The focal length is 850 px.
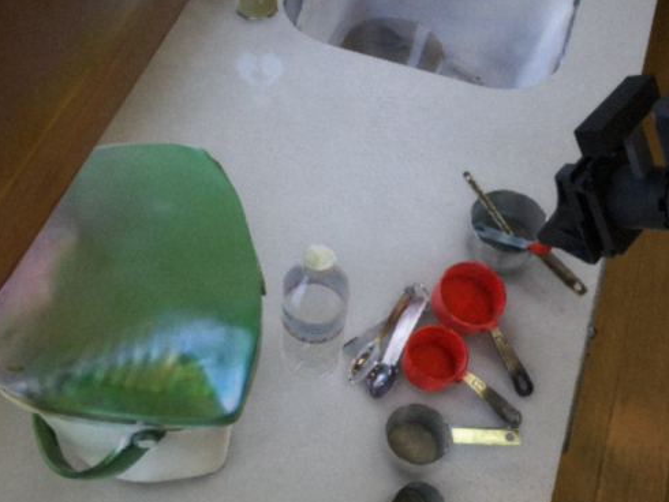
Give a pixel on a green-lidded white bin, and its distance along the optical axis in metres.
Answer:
(105, 371), 0.610 metres

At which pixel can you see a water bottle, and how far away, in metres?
[311,315], 0.741 metres

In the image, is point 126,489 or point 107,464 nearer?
point 107,464

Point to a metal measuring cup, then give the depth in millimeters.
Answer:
(422, 449), 834 millimeters

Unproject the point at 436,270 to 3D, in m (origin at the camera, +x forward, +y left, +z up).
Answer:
(0.956, -0.113, -0.022)

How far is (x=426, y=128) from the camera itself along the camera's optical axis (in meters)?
1.077

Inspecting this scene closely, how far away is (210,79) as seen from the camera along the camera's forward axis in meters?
1.106

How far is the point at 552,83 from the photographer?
3.720 ft

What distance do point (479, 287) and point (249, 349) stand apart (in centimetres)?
36.7

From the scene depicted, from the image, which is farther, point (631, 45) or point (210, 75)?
point (631, 45)

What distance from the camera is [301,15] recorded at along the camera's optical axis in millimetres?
1220

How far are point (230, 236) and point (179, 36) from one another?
0.542m

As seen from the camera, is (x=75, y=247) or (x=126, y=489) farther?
(x=126, y=489)

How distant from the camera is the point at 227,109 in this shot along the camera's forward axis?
3.534 feet

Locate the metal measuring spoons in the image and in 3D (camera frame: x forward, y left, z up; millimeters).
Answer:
[373,374], at (874, -40, -127)

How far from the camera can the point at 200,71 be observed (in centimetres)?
111.3

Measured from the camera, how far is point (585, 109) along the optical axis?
1110 mm

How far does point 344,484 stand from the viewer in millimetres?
810

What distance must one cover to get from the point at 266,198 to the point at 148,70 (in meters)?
0.263

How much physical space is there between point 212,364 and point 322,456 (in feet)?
0.793

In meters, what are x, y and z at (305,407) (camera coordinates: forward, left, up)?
(0.853, 0.030, -0.157)

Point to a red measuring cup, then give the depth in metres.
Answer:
(423,355), 0.888 metres
